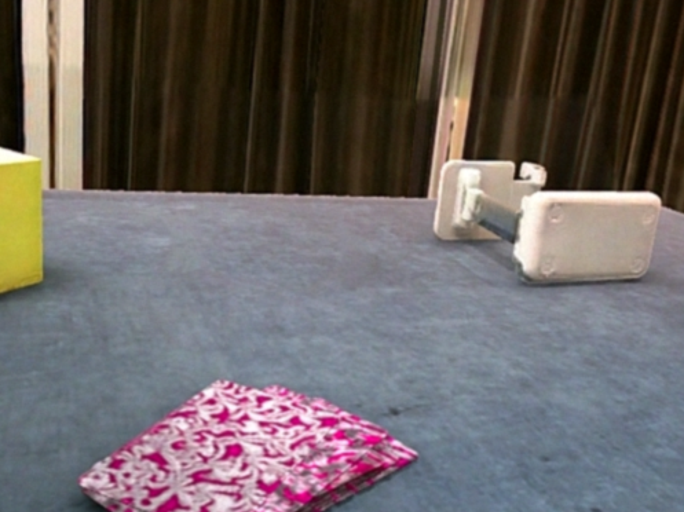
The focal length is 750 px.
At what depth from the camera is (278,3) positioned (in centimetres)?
97.2

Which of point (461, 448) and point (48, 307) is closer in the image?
point (461, 448)

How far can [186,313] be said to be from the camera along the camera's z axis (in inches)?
15.85

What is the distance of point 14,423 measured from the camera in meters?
0.285

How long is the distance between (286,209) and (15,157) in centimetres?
27.4

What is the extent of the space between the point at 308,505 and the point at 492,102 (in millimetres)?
929

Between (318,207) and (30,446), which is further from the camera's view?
(318,207)

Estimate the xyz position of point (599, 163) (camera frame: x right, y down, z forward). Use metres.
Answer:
(0.376, -0.136, 1.094)

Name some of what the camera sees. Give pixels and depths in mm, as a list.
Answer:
- white phone stand (556,223): 496 mm

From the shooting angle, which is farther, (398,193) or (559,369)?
(398,193)

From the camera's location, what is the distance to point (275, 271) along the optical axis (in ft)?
1.582

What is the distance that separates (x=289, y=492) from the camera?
0.251m

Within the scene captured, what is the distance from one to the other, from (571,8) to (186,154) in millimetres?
571

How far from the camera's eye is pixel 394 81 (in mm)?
1083

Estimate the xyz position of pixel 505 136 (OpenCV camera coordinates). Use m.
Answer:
(0.242, -0.176, 1.106)

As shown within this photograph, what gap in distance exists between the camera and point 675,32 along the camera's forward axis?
1.031 m

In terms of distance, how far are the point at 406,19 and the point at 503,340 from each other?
0.758 meters

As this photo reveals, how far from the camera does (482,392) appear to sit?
13.71 inches
